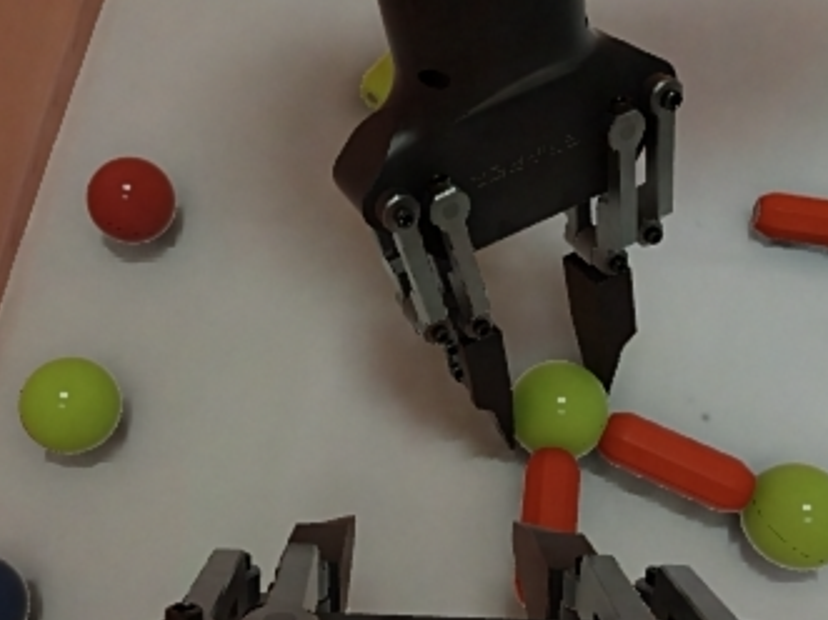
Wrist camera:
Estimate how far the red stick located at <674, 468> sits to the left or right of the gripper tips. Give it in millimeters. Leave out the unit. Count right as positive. +80
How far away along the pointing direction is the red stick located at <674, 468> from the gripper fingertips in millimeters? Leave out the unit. 45
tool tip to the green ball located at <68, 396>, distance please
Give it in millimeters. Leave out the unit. 136
